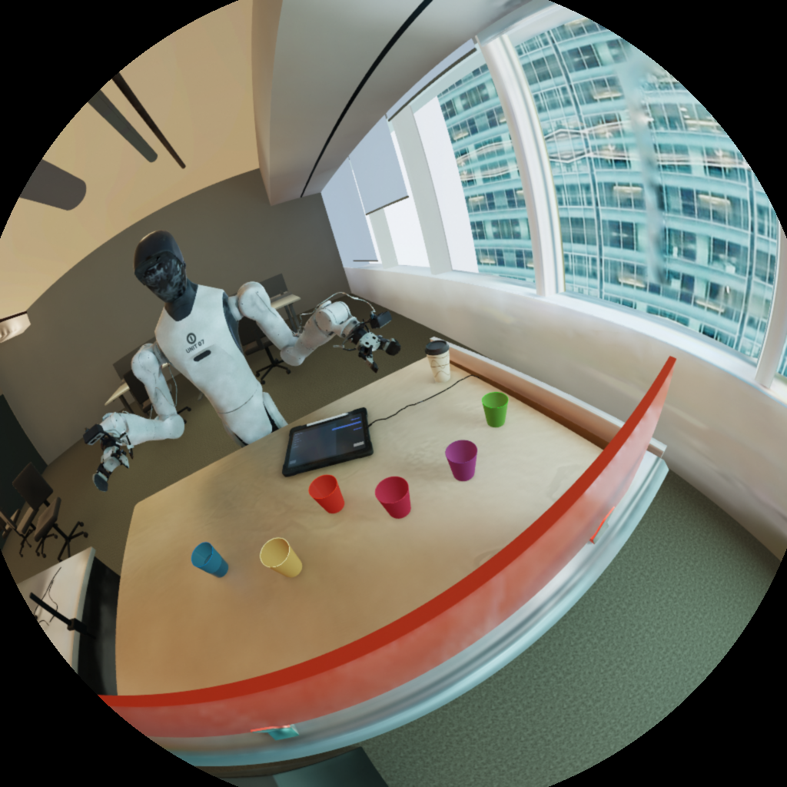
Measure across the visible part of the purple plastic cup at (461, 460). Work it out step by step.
Real size ≈ 10.5 cm
Edge pixels: (461, 439), (461, 480)
Size in pixels = 480 − 439 = 41 px
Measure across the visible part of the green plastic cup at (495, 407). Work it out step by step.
Real size ≈ 10.6 cm
Edge pixels: (495, 391), (495, 427)
Size in pixels = 427 − 391 = 36 px
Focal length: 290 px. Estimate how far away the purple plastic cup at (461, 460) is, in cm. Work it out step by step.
Distance = focal length × real size / size in pixels = 290 × 10.5 / 41 = 74.3 cm
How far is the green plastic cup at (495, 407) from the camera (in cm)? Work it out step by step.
Distance = focal length × real size / size in pixels = 290 × 10.6 / 36 = 85.4 cm
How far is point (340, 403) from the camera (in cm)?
116.6
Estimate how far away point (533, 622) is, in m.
0.340
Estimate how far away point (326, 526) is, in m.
0.681
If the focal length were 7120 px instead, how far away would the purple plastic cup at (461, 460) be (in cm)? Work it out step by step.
Distance = focal length × real size / size in pixels = 7120 × 10.5 / 41 = 1823.4 cm
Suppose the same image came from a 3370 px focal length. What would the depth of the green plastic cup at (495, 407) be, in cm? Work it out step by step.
Distance = focal length × real size / size in pixels = 3370 × 10.6 / 36 = 992.3 cm
